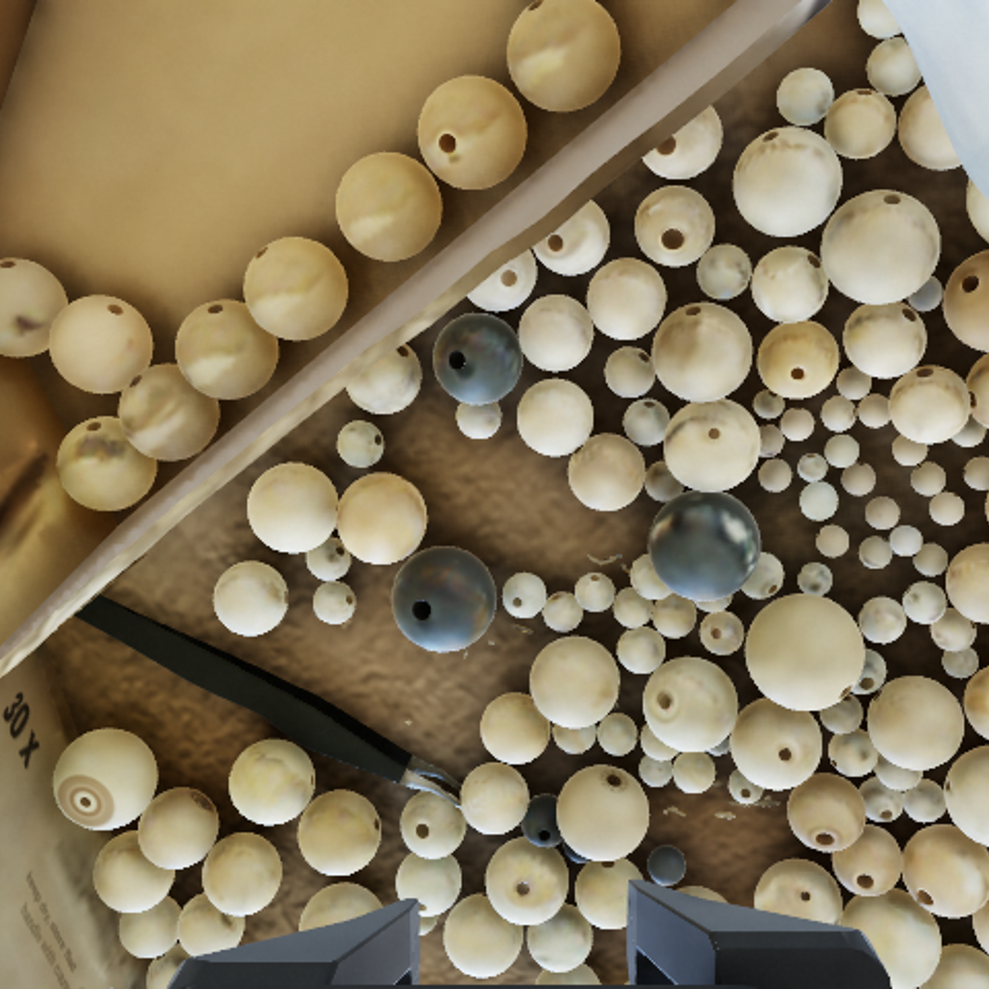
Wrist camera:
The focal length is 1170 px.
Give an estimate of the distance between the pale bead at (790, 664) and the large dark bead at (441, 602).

3.5 in

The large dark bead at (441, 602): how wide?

1.1 in

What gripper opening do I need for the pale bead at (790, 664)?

1.1 in

